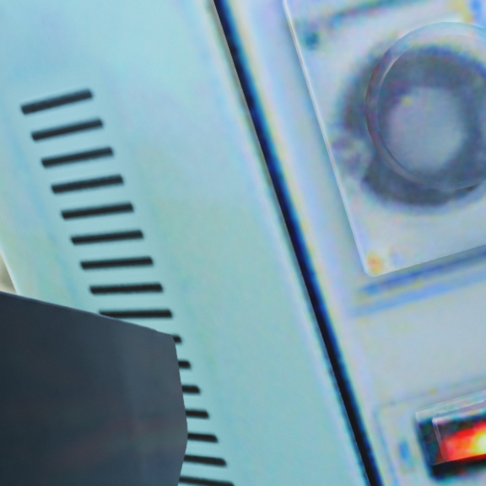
Input: Given the gripper's current pointing direction, how far ahead of the fingertips is the surface at (176,34)?
a. 11.3 centimeters b. 20.9 centimeters c. 3.3 centimeters d. 6.1 centimeters
Output: a. 11.3 centimeters
Input: If you want to line up with the surface at (176,34), is it a left or a right move?
a. right b. left
Output: b. left
